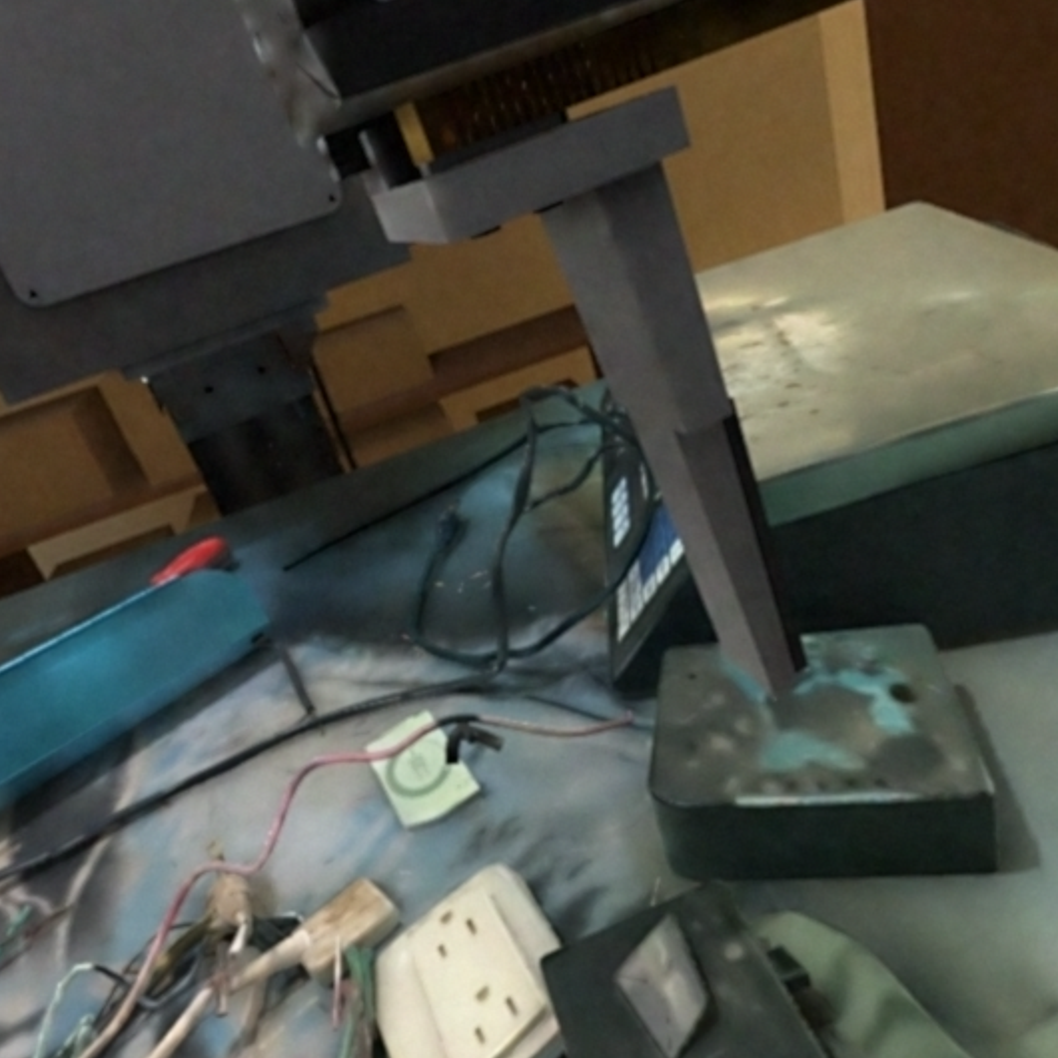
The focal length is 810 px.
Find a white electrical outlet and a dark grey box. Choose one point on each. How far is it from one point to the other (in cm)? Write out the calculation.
White electrical outlet: at (464, 981), depth ≈ 26.6 cm
Dark grey box: at (911, 779), depth ≈ 26.6 cm
Difference in the image plane ≈ 16.0 cm
Depth difference = 26.6 - 26.6 = 0.0 cm
Straight-line distance = √(difference in the image plane² + depth difference²) = √(16.0² + 0.0²) = 16.0 cm
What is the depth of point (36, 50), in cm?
49.5
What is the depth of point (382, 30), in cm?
6.6
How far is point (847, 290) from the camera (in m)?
0.49
